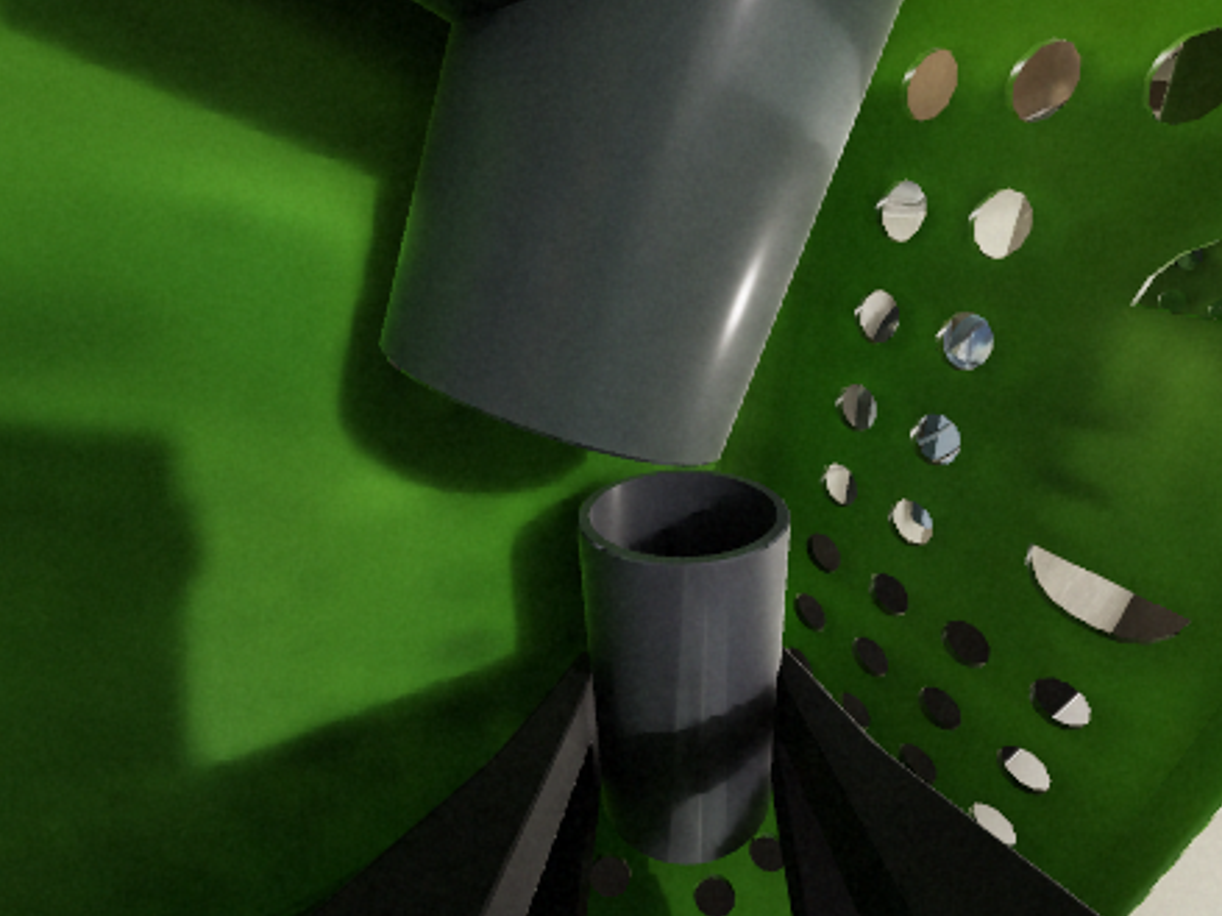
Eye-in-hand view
> Hey, how wide's the grey short pipe at (658,569) in centimetres? No need to be exact.
3 centimetres.
> What is the real-world size of the grey short pipe at (658,569) at its longest in centimetres? No need to be exact.
6 centimetres.
